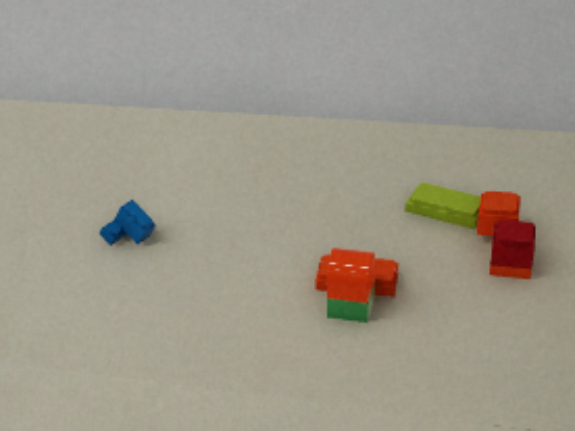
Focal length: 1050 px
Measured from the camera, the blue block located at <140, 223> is eighty-eight centimetres away.
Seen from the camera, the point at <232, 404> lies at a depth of seventy-four centimetres.
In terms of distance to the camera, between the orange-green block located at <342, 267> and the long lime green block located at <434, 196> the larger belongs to the long lime green block.
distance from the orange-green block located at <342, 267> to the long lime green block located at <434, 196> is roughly sixteen centimetres
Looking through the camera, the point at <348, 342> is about seventy-nine centimetres away.
